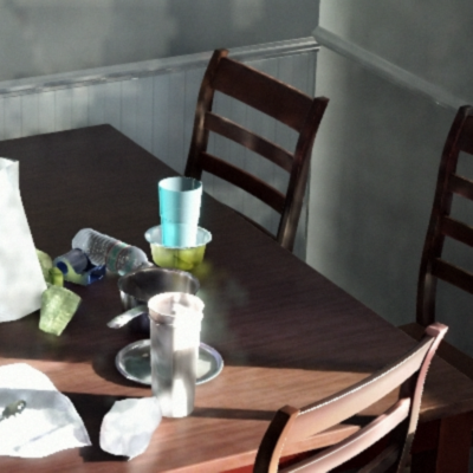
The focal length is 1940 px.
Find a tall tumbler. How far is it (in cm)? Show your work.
Position in the image: (179, 389)
Opposite edges: (175, 292), (175, 417)
Size in the image = 417 − 292 = 125 px
Physical size ≈ 21.3 cm
Depth = focal length × physical size / size in the image = 1940 × 21.3 / 125 = 330.6 cm
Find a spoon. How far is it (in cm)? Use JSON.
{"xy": [10, 413], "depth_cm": 332.0}
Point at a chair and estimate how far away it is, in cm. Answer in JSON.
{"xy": [330, 407], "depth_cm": 301.4}
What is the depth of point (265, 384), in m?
3.43
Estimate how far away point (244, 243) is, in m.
4.00
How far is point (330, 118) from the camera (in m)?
4.85
